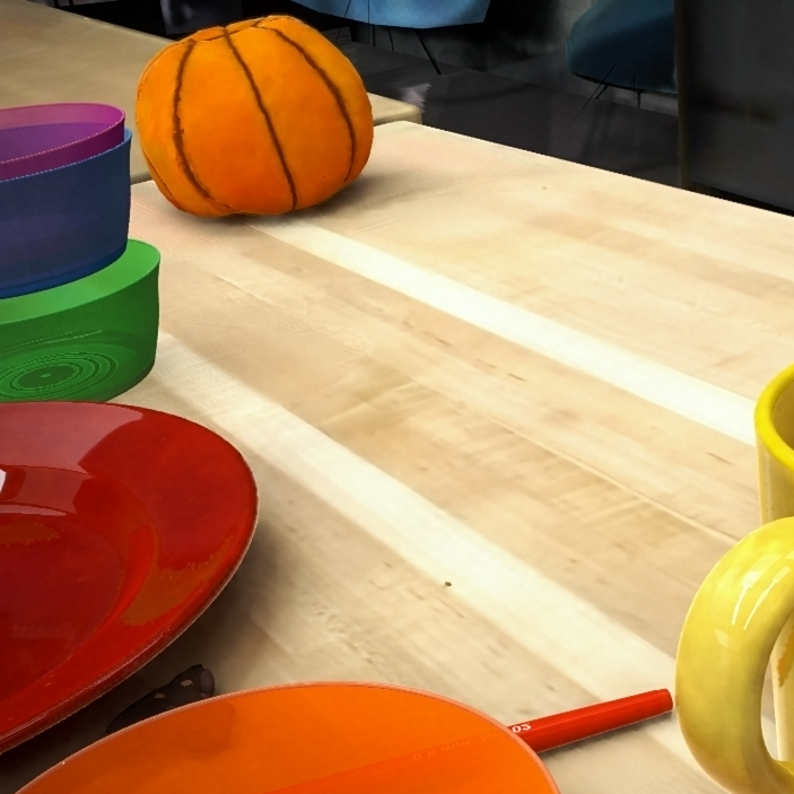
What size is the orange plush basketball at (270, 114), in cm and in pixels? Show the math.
True size ≈ 13.8 cm
Edge pixels: (138, 145), (369, 92)
Size in pixels = sqrt((369 - 138)^2 + (145 - 92)^2) = 237 px
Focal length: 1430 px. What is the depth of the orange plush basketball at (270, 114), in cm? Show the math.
Depth = focal length * true size / size in pixels = 1430 * 13.8 / 237 = 83.3 cm
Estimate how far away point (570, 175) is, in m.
0.88
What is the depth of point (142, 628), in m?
0.39
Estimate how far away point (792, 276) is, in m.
0.67
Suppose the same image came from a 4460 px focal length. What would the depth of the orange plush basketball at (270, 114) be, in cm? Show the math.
Depth = focal length * true size / size in pixels = 4460 * 13.8 / 237 = 259.7 cm
